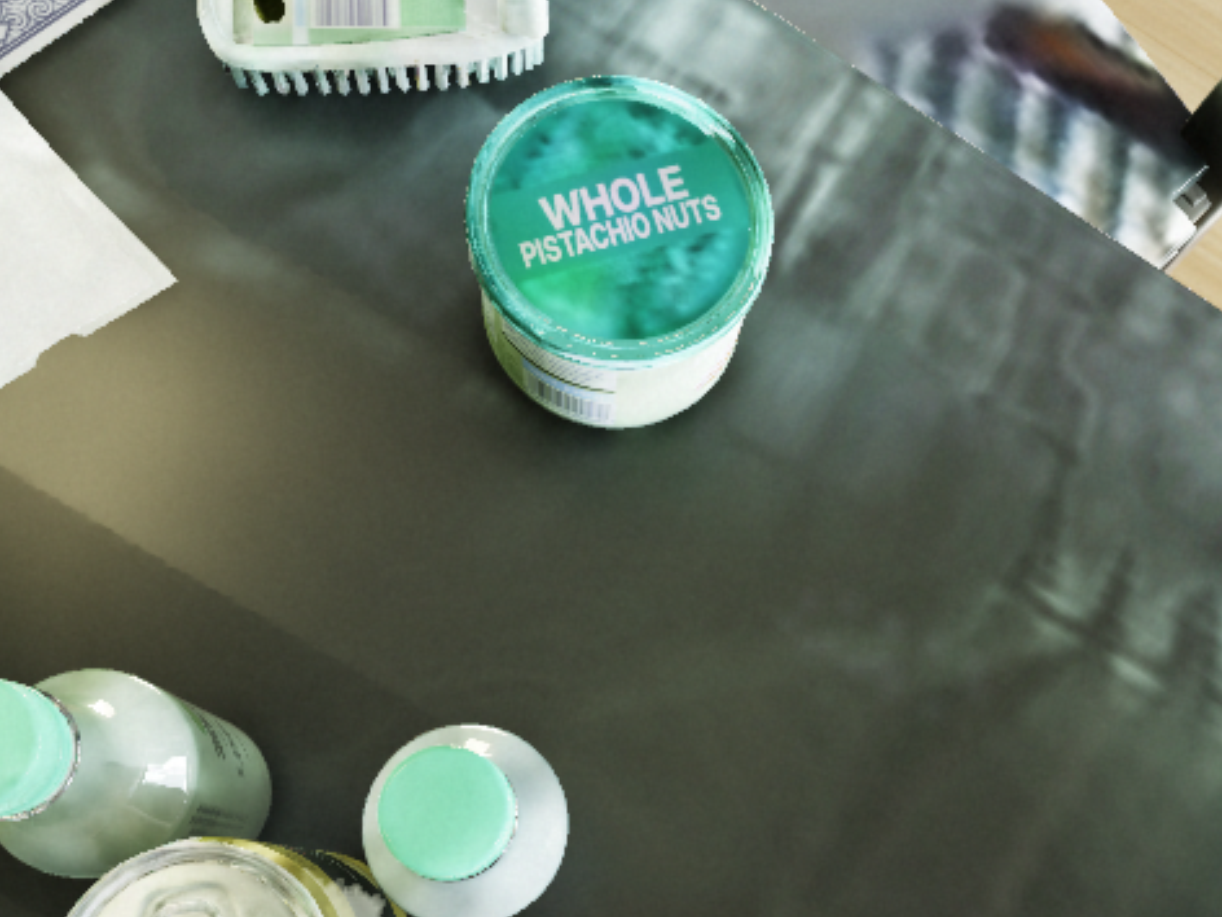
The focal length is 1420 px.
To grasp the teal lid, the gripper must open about nine centimetres.
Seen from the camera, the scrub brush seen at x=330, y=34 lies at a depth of forty-four centimetres.
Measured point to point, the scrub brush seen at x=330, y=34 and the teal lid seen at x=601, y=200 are eleven centimetres apart.
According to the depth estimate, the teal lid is forty-one centimetres from the camera.
